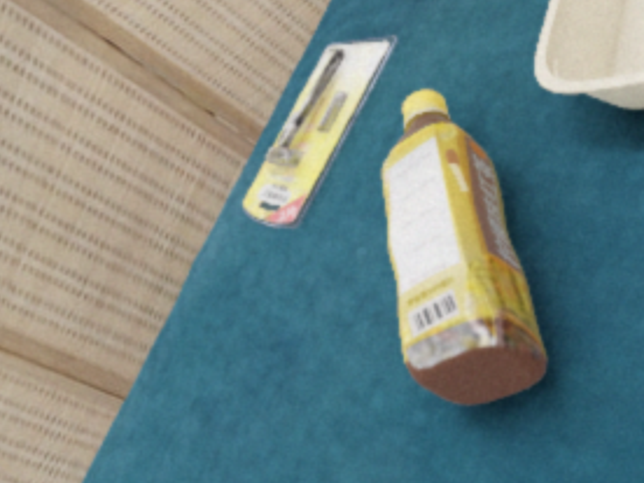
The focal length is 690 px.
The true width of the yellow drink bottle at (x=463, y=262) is 67 mm.
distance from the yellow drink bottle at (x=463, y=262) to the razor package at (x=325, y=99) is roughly 318 mm
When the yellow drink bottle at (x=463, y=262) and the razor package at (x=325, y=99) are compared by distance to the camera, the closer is the yellow drink bottle.
